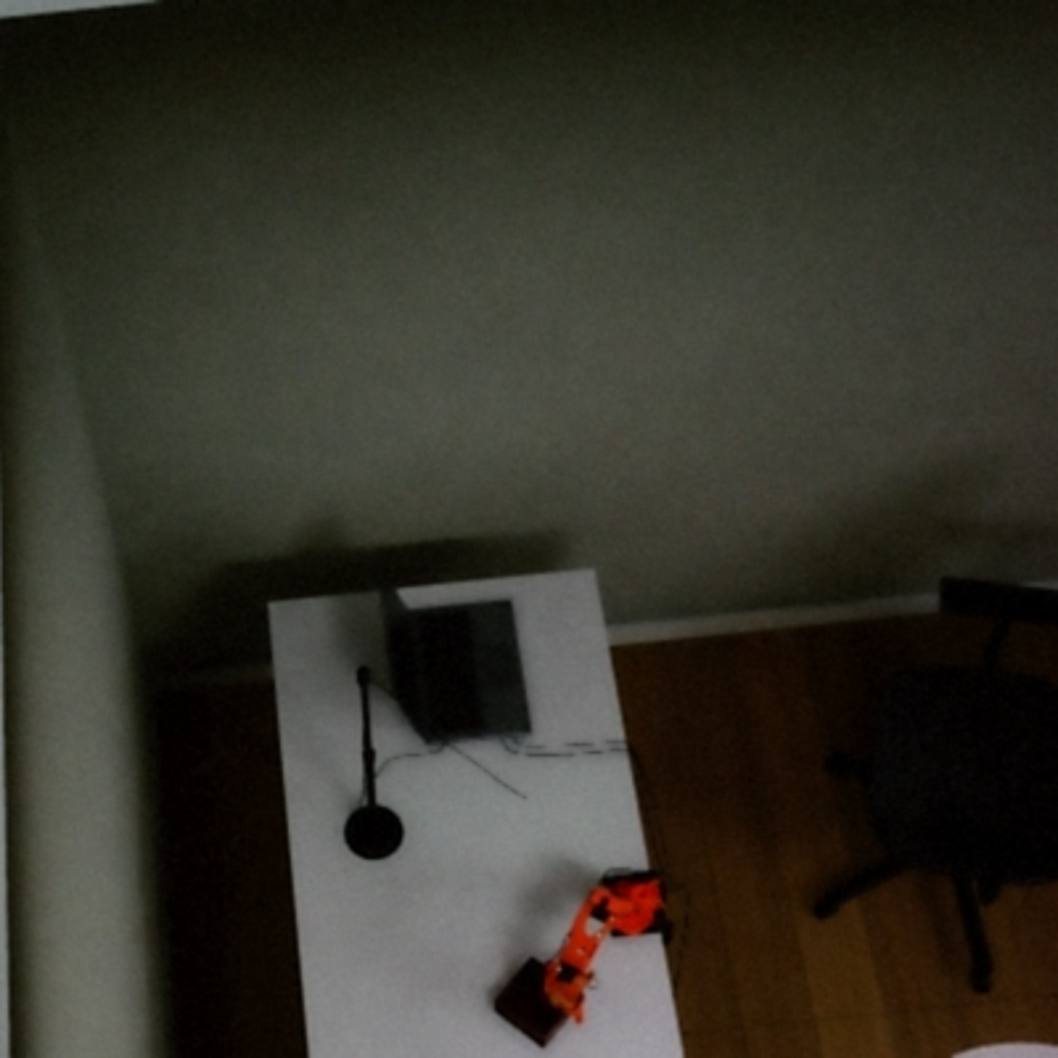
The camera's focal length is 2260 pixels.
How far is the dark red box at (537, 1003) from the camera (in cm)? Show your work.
Physical size ~ 13.5 cm
Opposite edges: (510, 981), (563, 1025)
Size in pixels = sqrt((563 - 510)**2 + (1025 - 981)**2) = 69 px
Depth = focal length * physical size / size in pixels = 2260 * 13.5 / 69 = 442.2 cm
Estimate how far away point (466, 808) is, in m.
4.532
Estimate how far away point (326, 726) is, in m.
4.649
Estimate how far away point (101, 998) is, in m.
3.780
